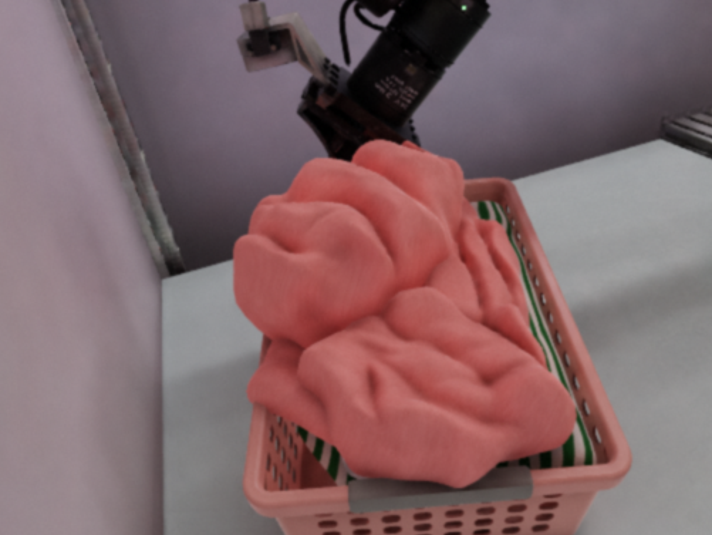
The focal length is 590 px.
Query: Give the 3D distance separating point (x=554, y=416) and point (x=151, y=357).
Result: 397mm
Query: What's the depth of point (x=554, y=416) in this frame?
Result: 281mm
Query: Which is nearest the camera out of point (x=468, y=437) and point (x=228, y=403)?
Result: Point (x=468, y=437)
Query: depth from camera for point (x=37, y=241)
Result: 348mm
Query: From the camera, how far is point (x=299, y=182)?
Result: 371mm
Query: Say the depth of point (x=326, y=121).
Result: 439mm
